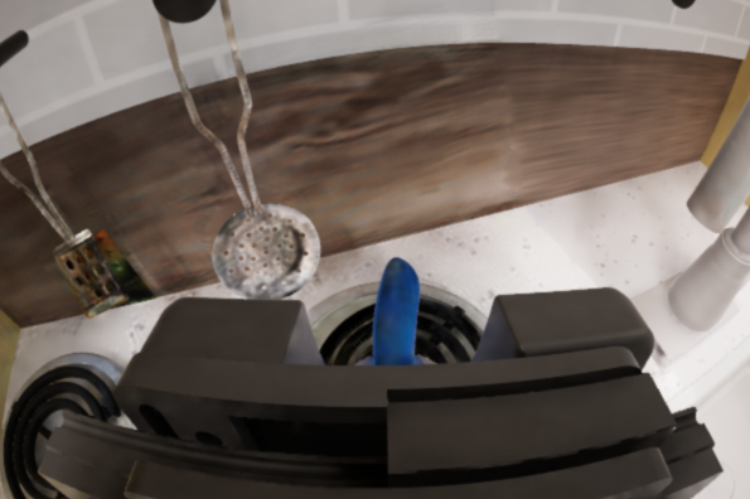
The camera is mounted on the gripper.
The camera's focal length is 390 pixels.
**Work out how far the gripper fingertips are from the metal strainer seen at (270,291).**
6.3 centimetres

**How far would the fingers have to move in a straight line to touch the metal slotted spatula seen at (71,248)?**
15.5 centimetres

